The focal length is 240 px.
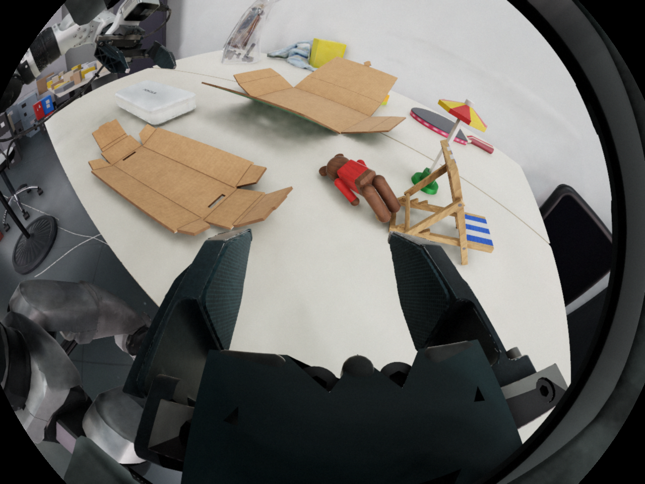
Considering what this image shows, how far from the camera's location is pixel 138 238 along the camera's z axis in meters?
0.17

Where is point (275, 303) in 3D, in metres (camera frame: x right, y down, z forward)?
(-0.033, 0.043, 0.166)

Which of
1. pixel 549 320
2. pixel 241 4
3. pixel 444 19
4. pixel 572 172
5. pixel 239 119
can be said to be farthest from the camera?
pixel 241 4

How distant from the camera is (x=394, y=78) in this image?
46.0cm

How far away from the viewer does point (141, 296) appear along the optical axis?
83.4 cm

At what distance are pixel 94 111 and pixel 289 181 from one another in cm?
50.5

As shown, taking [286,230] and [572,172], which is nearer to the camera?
[286,230]

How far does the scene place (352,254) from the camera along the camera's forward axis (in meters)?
0.21

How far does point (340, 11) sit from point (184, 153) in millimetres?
747

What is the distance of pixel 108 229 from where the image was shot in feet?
0.54

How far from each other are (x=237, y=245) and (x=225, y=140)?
258mm

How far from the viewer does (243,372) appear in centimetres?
2.2

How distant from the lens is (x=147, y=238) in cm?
17.1

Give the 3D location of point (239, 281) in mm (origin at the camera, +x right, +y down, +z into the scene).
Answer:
(-30, 14, 84)

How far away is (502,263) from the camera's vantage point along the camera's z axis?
24.9cm

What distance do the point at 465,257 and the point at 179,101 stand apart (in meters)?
0.44
